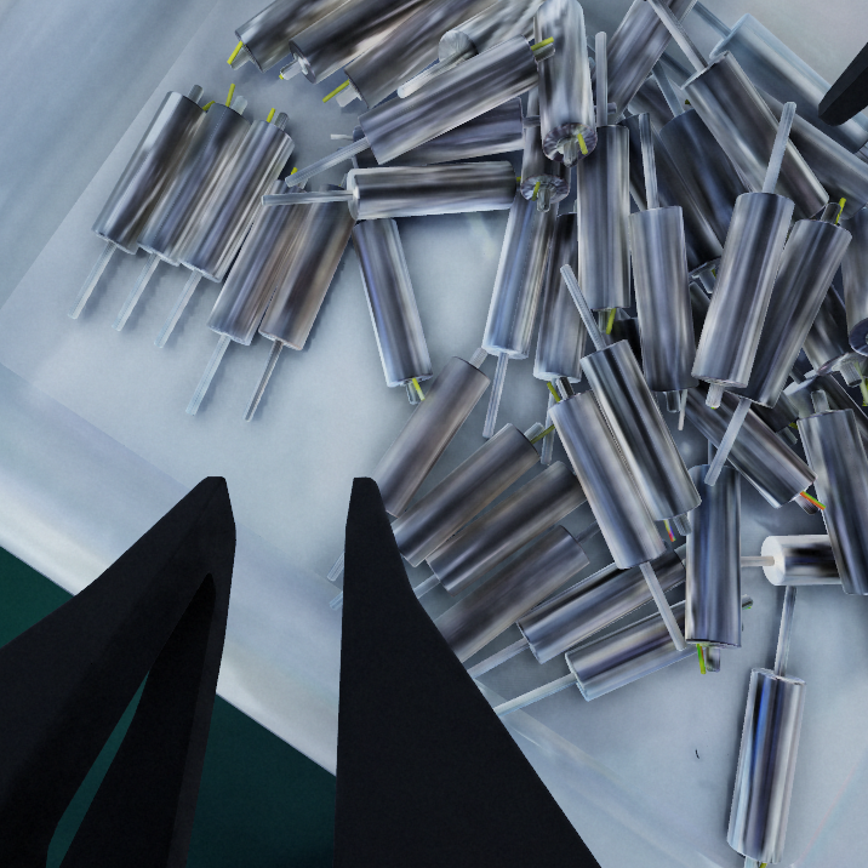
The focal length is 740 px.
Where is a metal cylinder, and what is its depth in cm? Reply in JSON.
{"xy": [646, 456], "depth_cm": 20.3}
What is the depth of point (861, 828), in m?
0.21
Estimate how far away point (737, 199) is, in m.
0.20
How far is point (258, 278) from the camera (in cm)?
22.3
